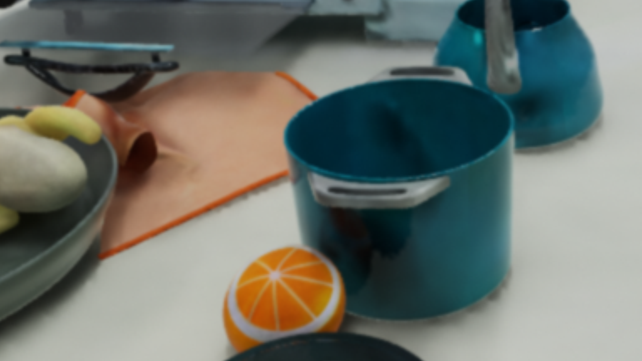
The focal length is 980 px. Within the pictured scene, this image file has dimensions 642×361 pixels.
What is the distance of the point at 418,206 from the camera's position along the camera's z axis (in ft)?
1.438

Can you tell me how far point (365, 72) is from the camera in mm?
753

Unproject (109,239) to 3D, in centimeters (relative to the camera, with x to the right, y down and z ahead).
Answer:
(-12.0, 3.4, 57.4)

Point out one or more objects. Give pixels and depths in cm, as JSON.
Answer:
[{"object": "teal kettle", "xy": [544, 47], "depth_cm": 59.8}, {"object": "teal pot", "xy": [398, 249], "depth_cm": 45.1}, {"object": "yellow stuffed banana", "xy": [9, 169], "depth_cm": 54.8}]

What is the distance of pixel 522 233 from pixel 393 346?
152mm

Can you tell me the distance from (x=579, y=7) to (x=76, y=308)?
516 mm

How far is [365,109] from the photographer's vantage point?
0.533 m

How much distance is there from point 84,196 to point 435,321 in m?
0.248

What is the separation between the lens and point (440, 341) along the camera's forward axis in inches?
18.12

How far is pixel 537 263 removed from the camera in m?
0.506

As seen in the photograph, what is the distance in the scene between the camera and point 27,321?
51.5 cm

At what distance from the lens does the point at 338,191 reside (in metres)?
0.434

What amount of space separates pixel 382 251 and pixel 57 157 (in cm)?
20.0

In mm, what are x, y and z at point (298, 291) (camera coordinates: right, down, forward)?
(-10, 49, 441)

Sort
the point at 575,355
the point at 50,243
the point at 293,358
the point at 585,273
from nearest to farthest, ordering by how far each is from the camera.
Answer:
the point at 293,358 < the point at 575,355 < the point at 585,273 < the point at 50,243

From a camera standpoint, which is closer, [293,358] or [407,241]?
[293,358]

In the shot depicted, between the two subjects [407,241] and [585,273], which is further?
[585,273]

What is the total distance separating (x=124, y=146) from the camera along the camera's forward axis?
0.605m
